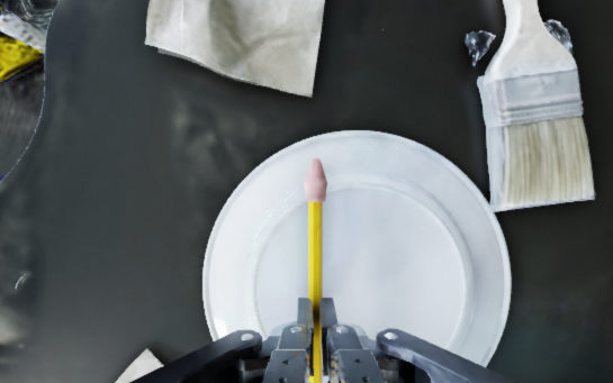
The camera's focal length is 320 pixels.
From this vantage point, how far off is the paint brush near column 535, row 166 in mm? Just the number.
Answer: 184
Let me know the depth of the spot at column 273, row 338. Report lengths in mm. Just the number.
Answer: 132
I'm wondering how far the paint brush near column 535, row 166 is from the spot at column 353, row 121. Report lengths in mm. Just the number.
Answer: 109
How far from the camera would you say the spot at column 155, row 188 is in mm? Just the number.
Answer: 197
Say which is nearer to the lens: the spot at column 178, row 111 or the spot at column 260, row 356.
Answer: spot at column 260, row 356
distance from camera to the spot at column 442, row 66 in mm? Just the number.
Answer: 195
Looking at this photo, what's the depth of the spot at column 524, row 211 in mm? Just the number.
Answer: 197
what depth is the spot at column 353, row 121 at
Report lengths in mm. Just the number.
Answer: 196
